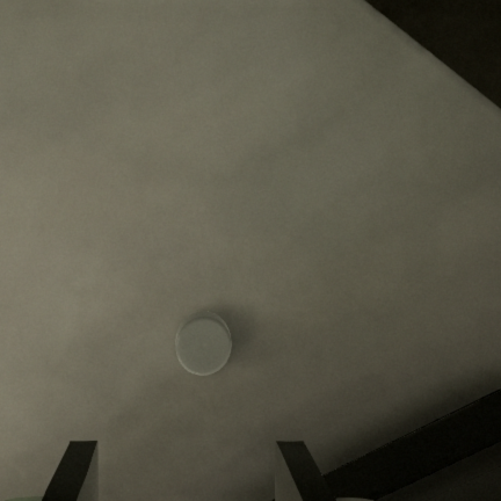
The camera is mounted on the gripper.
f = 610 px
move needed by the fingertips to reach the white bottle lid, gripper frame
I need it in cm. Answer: right 0.8 centimetres; up 0.5 centimetres; forward 12.2 centimetres
